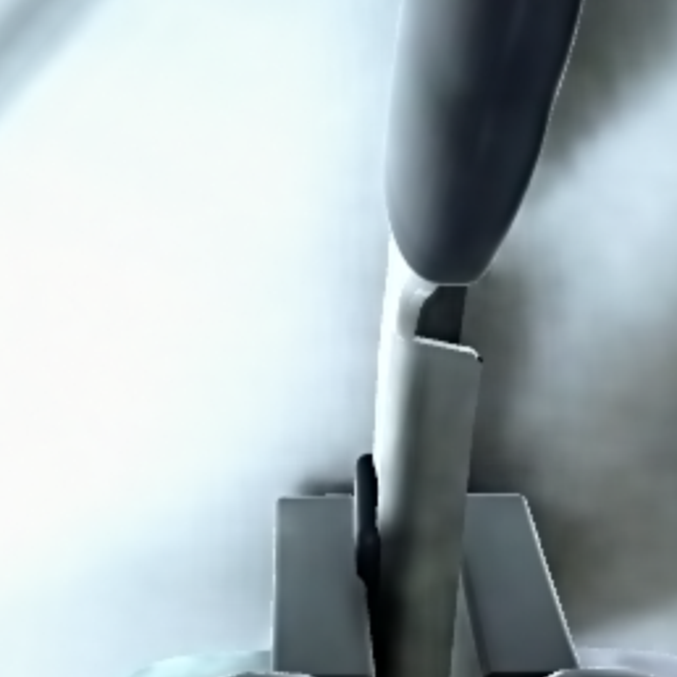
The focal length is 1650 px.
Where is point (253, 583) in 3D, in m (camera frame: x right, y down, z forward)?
(-0.008, 0.023, 0.155)

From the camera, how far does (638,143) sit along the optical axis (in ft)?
0.435

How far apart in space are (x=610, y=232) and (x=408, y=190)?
0.039 m

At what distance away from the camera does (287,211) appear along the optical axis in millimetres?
135

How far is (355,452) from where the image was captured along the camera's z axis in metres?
0.148

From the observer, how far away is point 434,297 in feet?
0.412

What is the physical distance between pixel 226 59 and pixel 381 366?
0.027 m

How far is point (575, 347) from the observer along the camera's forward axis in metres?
0.143

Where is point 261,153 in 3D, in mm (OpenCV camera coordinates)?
(-6, -15, 132)

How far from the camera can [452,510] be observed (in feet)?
0.402

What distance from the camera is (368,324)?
0.141 metres

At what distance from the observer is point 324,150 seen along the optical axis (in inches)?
5.21

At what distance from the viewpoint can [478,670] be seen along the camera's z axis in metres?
0.116

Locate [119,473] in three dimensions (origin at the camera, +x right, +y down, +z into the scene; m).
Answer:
(-0.020, 0.012, 0.148)
